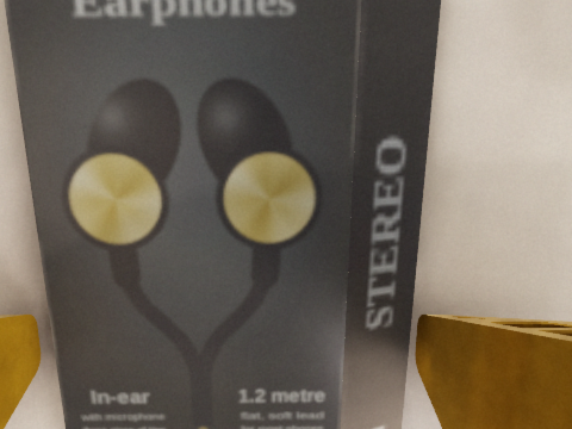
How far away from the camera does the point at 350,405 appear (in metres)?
0.090

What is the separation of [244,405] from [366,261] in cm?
4.8

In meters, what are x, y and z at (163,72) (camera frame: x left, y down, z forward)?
(0.025, -0.029, 0.069)

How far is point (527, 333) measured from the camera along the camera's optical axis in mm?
54

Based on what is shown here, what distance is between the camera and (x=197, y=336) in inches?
3.23

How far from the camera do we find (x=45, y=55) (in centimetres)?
6.7

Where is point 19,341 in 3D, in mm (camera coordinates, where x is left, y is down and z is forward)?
(62, 30, 76)

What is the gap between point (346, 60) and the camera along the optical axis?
7.2 cm

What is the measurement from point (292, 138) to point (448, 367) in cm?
5.9

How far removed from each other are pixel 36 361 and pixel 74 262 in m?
0.030

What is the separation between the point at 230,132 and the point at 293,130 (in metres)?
0.013

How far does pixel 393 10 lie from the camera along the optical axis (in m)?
0.073

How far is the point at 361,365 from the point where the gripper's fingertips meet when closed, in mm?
35

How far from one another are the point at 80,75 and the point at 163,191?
2.9 centimetres

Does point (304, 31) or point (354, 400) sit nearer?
point (304, 31)

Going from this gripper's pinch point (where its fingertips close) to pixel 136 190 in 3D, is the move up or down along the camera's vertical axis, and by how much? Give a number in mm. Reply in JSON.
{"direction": "up", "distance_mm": 36}

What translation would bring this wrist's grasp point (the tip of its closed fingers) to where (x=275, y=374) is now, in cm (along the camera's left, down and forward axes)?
(-1.2, 0.9, -0.2)

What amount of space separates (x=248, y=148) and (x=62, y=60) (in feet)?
0.137

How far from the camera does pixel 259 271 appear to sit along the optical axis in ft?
0.262

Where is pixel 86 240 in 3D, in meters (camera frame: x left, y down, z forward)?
(0.045, 0.006, 0.075)

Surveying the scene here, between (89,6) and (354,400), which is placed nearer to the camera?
(89,6)

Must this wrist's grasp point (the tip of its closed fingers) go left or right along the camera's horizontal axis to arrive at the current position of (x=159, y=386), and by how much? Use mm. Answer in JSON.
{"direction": "left", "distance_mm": 17}

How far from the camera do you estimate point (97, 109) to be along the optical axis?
7.0cm

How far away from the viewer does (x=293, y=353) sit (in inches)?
3.35
